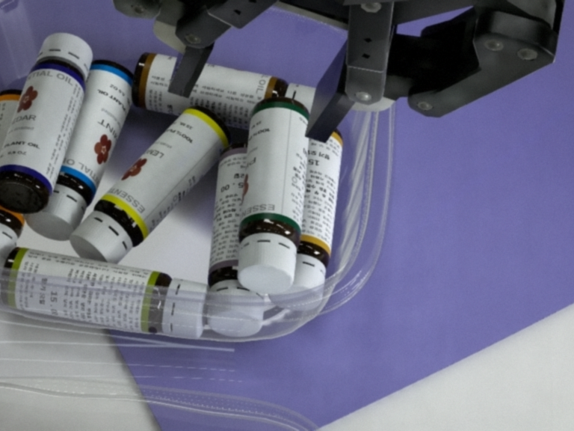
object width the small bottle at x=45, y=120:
0.9 inches.
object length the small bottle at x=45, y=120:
2.6 inches.
